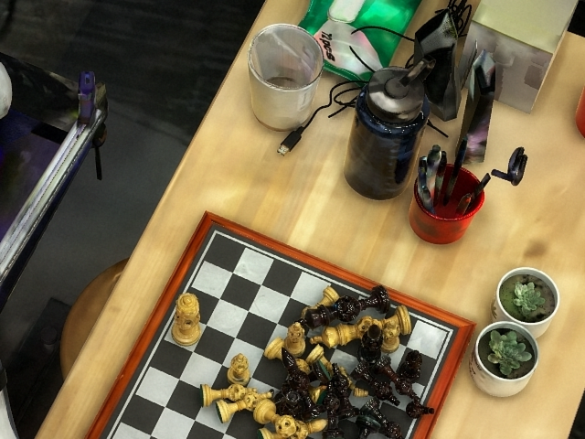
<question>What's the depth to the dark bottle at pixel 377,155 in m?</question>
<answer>1.82 m</answer>
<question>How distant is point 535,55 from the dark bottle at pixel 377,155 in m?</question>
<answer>0.26 m</answer>
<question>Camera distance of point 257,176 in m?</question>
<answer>1.93 m</answer>
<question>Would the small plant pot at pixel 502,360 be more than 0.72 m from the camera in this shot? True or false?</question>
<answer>True</answer>
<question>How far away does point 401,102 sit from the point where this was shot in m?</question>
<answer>1.75 m</answer>
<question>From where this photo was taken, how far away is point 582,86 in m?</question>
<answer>2.03 m</answer>
